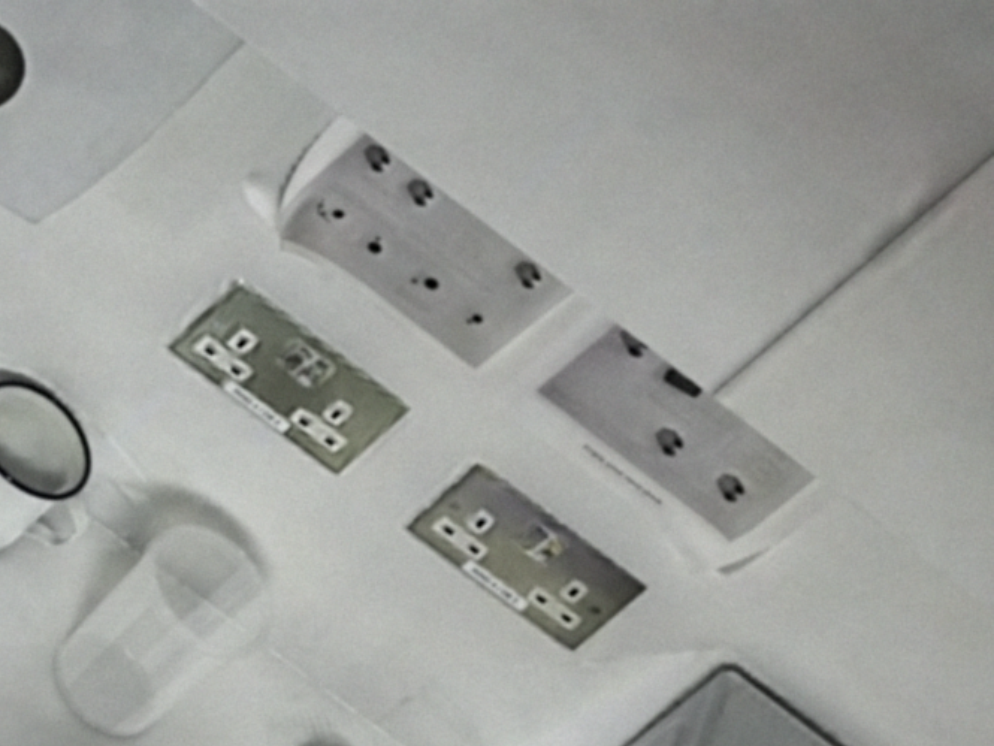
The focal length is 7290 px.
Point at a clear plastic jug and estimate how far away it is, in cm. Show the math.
Pixel: (174, 609)
Endpoints: (63, 692), (252, 562)
Apparent span = sqrt((252 - 63)**2 + (692 - 562)**2) = 229 px
True span ~ 15.4 cm
Depth = focal length * true span / apparent span = 7290 * 15.4 / 229 = 490.2 cm
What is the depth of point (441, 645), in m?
4.966
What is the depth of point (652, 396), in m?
4.761
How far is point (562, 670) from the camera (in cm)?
495.1
